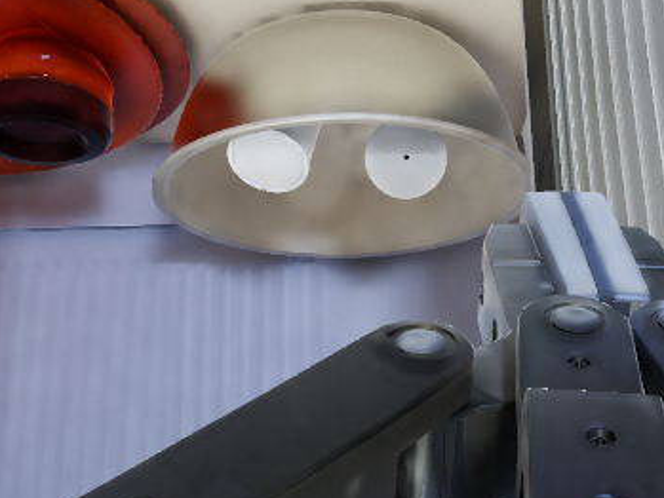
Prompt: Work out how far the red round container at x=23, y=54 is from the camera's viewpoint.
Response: ~502 mm

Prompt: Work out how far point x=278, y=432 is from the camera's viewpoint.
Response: ~104 mm

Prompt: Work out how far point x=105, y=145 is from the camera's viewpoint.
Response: ~530 mm

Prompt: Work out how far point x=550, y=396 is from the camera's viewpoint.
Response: ~101 mm

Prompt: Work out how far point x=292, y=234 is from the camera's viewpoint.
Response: ~618 mm

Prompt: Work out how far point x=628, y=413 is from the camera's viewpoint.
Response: ~98 mm

